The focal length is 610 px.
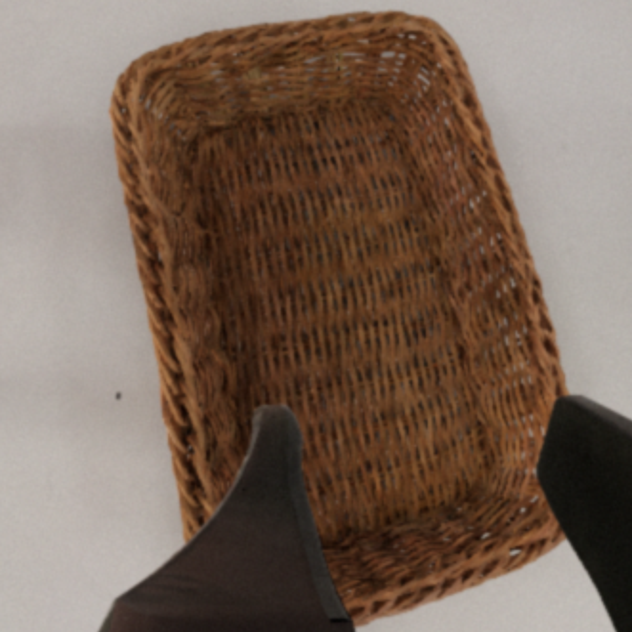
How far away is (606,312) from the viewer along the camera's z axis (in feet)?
1.229

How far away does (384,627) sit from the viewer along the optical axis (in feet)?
1.029

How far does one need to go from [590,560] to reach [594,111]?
1.271 feet

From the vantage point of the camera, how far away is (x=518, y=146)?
1.259 ft

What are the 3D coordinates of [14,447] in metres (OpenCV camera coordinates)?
(-0.160, 0.073, 0.293)

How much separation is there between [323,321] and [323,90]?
0.439ft

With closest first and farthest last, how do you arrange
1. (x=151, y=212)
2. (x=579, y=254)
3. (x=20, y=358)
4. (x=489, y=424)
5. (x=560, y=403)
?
(x=560, y=403)
(x=151, y=212)
(x=20, y=358)
(x=489, y=424)
(x=579, y=254)

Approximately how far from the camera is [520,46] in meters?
0.402

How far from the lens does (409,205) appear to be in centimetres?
34.0

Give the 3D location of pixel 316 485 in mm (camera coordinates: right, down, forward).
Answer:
(1, 86, 301)

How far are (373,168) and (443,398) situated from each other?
0.133 meters

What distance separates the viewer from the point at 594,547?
108 mm

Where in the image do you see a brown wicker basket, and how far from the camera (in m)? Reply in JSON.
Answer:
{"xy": [174, 189], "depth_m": 0.303}

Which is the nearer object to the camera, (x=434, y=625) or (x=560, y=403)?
(x=560, y=403)

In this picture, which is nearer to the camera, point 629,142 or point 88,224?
point 88,224

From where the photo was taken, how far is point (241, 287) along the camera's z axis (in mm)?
314

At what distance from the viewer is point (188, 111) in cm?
31.3

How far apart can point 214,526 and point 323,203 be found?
0.889 ft
